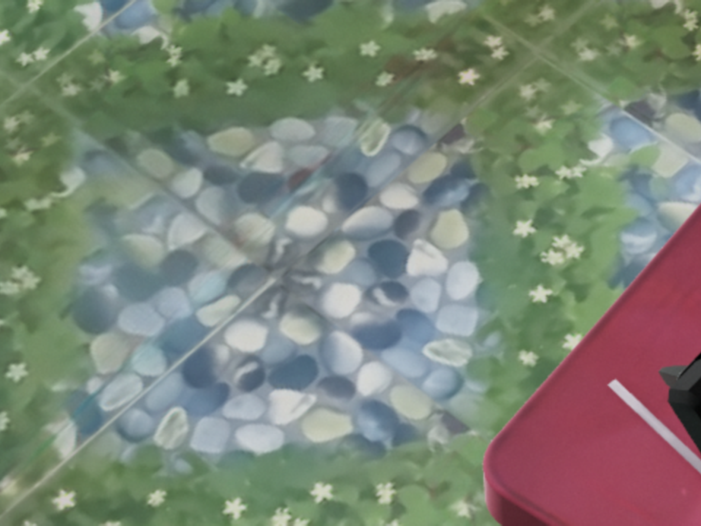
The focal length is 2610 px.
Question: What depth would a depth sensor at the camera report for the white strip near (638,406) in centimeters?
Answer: 197 cm

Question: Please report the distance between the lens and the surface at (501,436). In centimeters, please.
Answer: 197 cm

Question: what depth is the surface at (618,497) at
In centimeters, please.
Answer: 193 cm

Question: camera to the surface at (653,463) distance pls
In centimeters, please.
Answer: 194 cm

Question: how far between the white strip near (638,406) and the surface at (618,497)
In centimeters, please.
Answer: 8 cm

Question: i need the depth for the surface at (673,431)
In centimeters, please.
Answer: 196 cm

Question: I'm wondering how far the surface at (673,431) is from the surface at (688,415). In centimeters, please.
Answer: 41 cm

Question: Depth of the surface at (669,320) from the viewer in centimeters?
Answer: 202 cm

